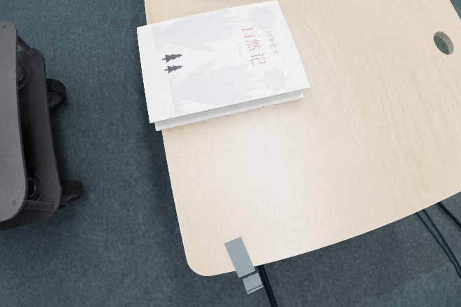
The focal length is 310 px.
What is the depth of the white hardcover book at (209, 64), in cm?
41.5
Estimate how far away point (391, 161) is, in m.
0.400
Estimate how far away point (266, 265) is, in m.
0.888
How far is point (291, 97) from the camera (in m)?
0.424
